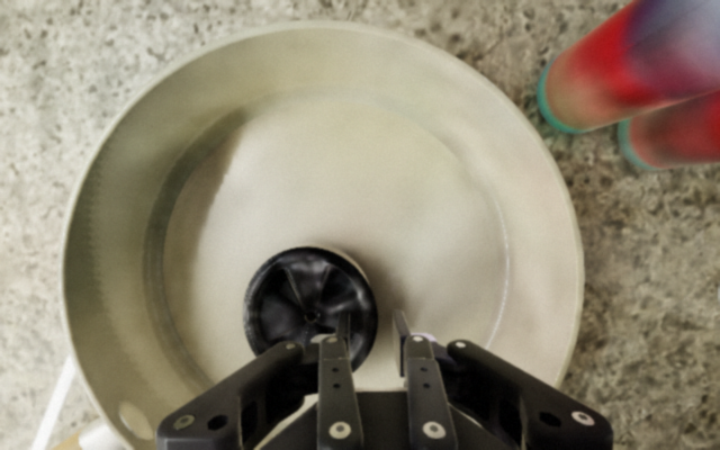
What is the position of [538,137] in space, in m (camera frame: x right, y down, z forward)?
(0.094, -0.046, 0.146)

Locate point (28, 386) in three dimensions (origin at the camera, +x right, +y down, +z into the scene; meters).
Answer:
(-0.254, 0.124, 0.213)

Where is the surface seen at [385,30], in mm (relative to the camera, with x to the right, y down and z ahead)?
(13, -98, 140)

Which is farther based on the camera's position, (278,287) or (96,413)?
(96,413)

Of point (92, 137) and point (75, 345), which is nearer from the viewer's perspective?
point (75, 345)

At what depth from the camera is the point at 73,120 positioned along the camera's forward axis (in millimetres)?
197

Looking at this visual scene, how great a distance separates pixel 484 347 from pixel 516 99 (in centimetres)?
18.2

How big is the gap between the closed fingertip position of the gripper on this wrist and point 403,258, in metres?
0.054

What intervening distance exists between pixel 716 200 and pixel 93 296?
16.89 inches

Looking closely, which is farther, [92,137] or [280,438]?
[92,137]

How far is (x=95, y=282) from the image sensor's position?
164 millimetres

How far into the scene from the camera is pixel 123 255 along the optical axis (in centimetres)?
17.8

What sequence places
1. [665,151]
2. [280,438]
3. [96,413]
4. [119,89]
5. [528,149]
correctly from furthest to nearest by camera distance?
[96,413], [119,89], [665,151], [528,149], [280,438]

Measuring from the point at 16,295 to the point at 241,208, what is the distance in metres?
0.183

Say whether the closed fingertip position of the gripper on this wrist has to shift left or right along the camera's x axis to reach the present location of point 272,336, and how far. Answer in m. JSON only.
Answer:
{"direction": "left", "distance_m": 0.065}

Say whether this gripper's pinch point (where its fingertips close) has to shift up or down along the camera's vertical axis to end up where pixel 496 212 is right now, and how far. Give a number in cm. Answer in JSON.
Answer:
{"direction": "up", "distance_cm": 7.3}

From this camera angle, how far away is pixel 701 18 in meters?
0.104

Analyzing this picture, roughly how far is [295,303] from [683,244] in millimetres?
291

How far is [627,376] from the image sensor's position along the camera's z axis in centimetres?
21.7

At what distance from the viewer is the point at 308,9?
7.57 inches

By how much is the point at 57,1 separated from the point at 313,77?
187 millimetres

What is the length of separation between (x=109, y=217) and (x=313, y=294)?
0.424 feet

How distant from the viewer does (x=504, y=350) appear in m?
0.194

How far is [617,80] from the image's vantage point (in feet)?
0.463

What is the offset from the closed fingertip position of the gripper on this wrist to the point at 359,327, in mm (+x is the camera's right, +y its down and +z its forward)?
(-8, 3, 6)

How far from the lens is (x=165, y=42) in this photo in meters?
0.193

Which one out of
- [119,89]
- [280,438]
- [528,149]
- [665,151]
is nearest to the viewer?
[280,438]
